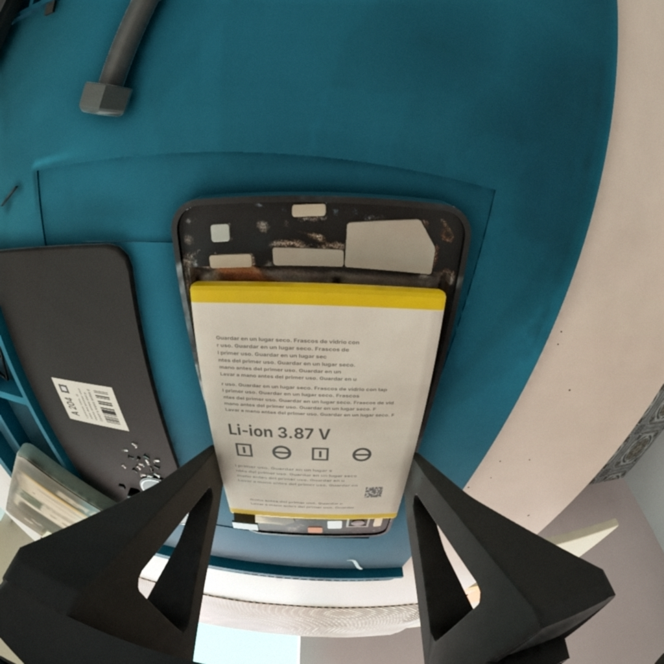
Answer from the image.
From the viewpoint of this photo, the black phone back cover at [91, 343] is 10 cm away.
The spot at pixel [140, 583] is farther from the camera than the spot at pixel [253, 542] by 11 cm.
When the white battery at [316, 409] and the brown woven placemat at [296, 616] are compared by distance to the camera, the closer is the white battery.
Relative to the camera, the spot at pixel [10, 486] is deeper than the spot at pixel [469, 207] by 5 cm.
